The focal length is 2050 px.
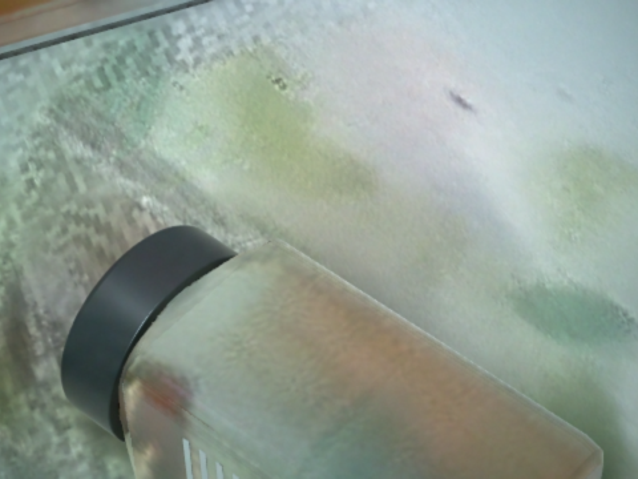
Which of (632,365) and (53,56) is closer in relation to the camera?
(632,365)

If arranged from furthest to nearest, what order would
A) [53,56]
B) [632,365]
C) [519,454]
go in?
[53,56], [632,365], [519,454]

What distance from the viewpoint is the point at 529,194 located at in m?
0.457

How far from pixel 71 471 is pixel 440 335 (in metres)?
0.083

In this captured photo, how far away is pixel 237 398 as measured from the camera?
0.368 metres

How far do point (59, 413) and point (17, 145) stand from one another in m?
0.076

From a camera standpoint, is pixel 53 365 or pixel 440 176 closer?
pixel 53 365

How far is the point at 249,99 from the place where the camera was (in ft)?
1.567

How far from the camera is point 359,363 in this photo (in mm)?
372

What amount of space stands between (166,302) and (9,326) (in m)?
0.063

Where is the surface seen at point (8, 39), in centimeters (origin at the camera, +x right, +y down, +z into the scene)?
(-8.5, -5.5, 55.9)

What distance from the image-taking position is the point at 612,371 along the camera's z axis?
1.396 ft

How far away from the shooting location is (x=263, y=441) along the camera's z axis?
36.2cm

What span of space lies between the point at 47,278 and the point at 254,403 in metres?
0.093

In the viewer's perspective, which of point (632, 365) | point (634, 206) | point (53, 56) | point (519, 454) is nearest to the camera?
point (519, 454)

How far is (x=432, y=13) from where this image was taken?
0.495 m

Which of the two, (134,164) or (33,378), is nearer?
(33,378)

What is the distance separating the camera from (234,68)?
0.484 m

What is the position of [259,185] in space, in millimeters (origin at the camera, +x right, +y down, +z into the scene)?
(-13, -12, 460)

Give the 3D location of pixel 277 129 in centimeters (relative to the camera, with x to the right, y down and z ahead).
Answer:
(-1.0, -2.5, 47.1)

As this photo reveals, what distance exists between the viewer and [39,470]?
1.352 ft

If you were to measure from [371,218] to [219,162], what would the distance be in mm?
38
